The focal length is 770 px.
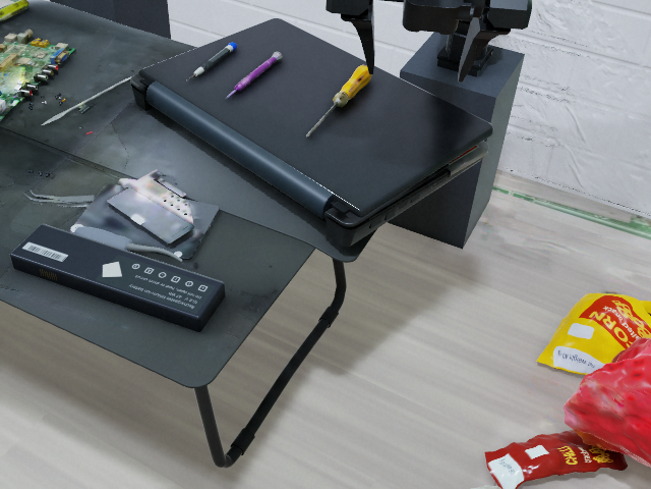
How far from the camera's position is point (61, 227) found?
0.796 meters

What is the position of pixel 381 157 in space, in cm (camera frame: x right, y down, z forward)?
(6.1, -9.4, 82.8)

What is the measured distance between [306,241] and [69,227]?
0.247 m

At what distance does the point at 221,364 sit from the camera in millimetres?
676

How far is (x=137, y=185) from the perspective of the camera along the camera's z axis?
830 millimetres

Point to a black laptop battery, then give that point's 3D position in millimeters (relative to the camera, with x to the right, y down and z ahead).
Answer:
[64, 259], at (-249, 14, 731)

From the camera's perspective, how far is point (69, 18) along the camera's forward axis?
1.135 meters

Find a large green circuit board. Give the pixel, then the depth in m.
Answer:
[18, 79], 0.993 m

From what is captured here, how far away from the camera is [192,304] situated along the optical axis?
69.5cm

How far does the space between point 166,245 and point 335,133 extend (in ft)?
0.745

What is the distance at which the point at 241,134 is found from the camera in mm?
849

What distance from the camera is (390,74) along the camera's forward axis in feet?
3.161

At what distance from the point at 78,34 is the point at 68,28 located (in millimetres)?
25

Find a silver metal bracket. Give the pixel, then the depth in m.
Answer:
(157,214), 0.797 m

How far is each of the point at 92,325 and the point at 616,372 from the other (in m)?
0.538

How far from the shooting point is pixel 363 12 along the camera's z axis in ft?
2.333

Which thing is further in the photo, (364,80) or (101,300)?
(364,80)

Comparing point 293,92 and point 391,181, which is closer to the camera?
point 391,181

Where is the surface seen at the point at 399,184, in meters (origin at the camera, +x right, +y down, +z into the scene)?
(0.076, -0.062, 0.792)

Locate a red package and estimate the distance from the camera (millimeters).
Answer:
(529,463), 894 millimeters

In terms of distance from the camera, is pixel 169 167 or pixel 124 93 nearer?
pixel 169 167
